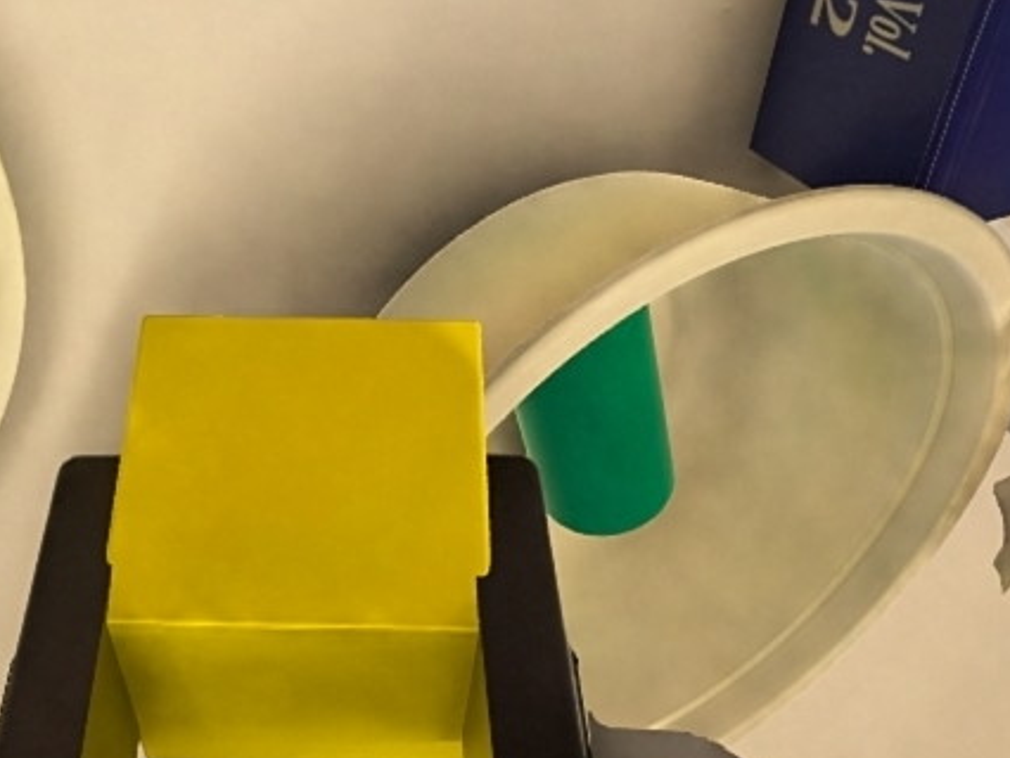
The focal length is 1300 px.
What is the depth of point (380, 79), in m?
0.221
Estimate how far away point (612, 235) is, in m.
0.214
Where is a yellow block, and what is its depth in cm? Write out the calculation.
Position in the image: (283, 441)
Edges: (109, 538), (490, 546)
Size in the image = √((490 − 109)² + (546 − 538)²) = 381 px
True size ≈ 3.0 cm
Distance from the camera = focal length × true size / size in the image = 1300 × 3.0 / 381 = 10.2 cm
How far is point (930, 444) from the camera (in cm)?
27.0
